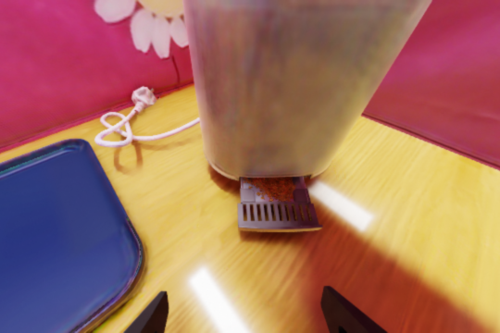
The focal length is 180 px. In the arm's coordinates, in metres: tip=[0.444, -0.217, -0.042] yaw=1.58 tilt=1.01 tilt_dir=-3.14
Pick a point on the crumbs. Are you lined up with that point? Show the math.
Crumbs: pixel (283, 181)
Where the gripper would land if lowered straight down: (240, 303)
Offset right in the image ≈ 0.044 m
Offset up in the image ≈ 0.091 m
Image right, in the arm's axes = (cos(yaw), sin(yaw)) = (cos(1.58), sin(1.58)) = (-0.009, 1.000)
Image up, in the arm's axes = (-sin(yaw), cos(yaw)) = (-1.000, -0.009)
Move = offset right × image right + offset up × image up = 0.044 × (-0.009, 1.000) + 0.091 × (-1.000, -0.009) = (-0.091, 0.043) m
Target = tip + move = (0.444, -0.217) + (-0.091, 0.043) = (0.353, -0.174) m
Distance to move = √((-0.091)² + 0.043²) = 0.101 m
Lined up (within 0.02 m)? 0.101 ≥ 0.02, so no
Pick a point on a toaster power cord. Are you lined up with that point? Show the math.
Toaster power cord: pixel (138, 138)
Where the gripper would land if lowered straight down: (240, 303)
Offset right in the image ≈ -0.126 m
Offset up in the image ≈ 0.167 m
Image right, in the arm's axes = (cos(yaw), sin(yaw)) = (cos(1.58), sin(1.58)) = (-0.009, 1.000)
Image up, in the arm's axes = (-sin(yaw), cos(yaw)) = (-1.000, -0.009)
Move = offset right × image right + offset up × image up = -0.126 × (-0.009, 1.000) + 0.167 × (-1.000, -0.009) = (-0.166, -0.128) m
Target = tip + move = (0.444, -0.217) + (-0.166, -0.128) = (0.278, -0.345) m
Distance to move = √((-0.166)² + (-0.128)²) = 0.210 m
Lined up (within 0.02 m)? 0.210 ≥ 0.02, so no
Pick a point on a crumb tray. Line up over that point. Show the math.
Crumb tray: pixel (263, 226)
Where the gripper would land if lowered straight down: (240, 303)
Offset right in the image ≈ 0.019 m
Offset up in the image ≈ 0.049 m
Image right, in the arm's axes = (cos(yaw), sin(yaw)) = (cos(1.58), sin(1.58)) = (-0.009, 1.000)
Image up, in the arm's axes = (-sin(yaw), cos(yaw)) = (-1.000, -0.009)
Move = offset right × image right + offset up × image up = 0.019 × (-0.009, 1.000) + 0.049 × (-1.000, -0.009) = (-0.049, 0.019) m
Target = tip + move = (0.444, -0.217) + (-0.049, 0.019) = (0.395, -0.198) m
Distance to move = √((-0.049)² + 0.019²) = 0.053 m
Already lined up (within 0.02 m)? 0.053 ≥ 0.02, so no
